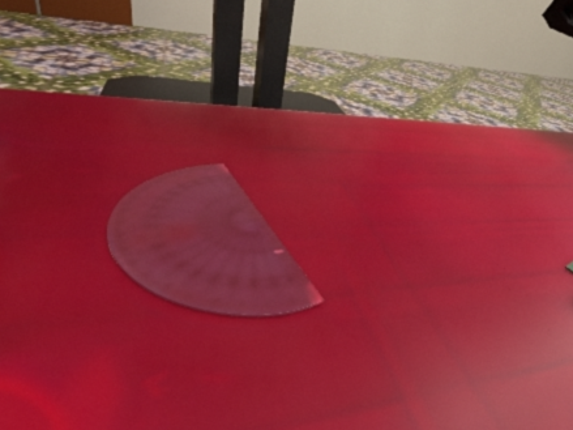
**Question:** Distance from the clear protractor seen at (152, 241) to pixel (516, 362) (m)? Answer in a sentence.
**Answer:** Going straight from pixel (516, 362) to the clear protractor seen at (152, 241) covers 0.130 metres.

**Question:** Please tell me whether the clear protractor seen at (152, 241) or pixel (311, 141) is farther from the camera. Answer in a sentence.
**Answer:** Ranking the clear protractor seen at (152, 241) and pixel (311, 141) by depth, the farther comes out as pixel (311, 141).

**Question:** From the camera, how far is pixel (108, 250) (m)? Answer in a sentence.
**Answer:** The distance between the lens and pixel (108, 250) is 0.146 metres.

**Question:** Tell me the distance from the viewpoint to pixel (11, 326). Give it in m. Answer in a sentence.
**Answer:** From the lens, pixel (11, 326) is about 0.117 metres away.

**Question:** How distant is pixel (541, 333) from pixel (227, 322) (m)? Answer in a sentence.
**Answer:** Pixel (227, 322) and pixel (541, 333) sit about 0.109 metres from each other.

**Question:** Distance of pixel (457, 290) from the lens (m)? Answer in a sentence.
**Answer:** The camera sees pixel (457, 290) at a depth of 0.146 metres.

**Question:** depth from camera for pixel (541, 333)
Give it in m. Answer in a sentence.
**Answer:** The distance between the lens and pixel (541, 333) is 0.131 metres.

